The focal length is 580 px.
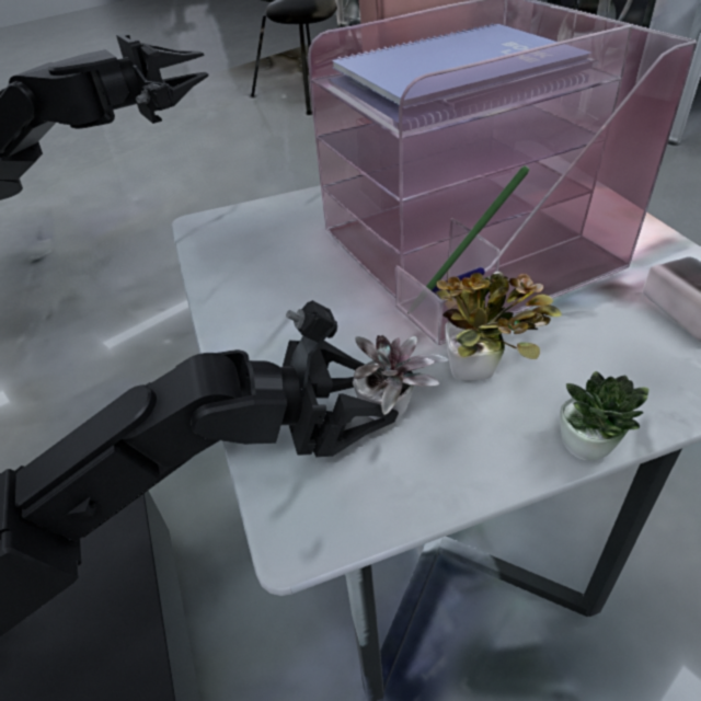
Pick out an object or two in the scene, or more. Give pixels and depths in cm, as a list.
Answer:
- green succulent (595, 411): 51.9 cm
- orange flower plant (474, 341): 55.7 cm
- green pencil (504, 192): 64.6 cm
- pinkish leaf plant (392, 382): 55.7 cm

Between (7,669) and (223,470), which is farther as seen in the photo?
(223,470)

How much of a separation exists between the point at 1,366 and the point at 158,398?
166.2 cm

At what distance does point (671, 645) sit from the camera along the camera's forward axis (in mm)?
1120

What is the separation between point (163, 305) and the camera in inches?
81.20

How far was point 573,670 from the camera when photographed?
109.8 cm

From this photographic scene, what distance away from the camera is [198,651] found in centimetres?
117.1

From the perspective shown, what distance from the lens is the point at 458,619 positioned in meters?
1.183

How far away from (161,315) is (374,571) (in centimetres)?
119.7

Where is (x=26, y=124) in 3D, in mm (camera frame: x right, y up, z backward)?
(-433, 303, -769)

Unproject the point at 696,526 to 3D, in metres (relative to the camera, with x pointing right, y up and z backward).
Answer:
(0.781, -0.398, -1.301)

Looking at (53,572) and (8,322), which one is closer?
(53,572)

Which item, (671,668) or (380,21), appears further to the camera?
(671,668)

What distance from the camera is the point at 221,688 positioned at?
43.95 inches

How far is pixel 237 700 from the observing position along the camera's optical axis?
109.9 centimetres

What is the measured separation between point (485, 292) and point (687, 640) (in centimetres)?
95.6

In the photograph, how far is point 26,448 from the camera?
1.603 m

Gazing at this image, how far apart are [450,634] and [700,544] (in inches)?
23.48
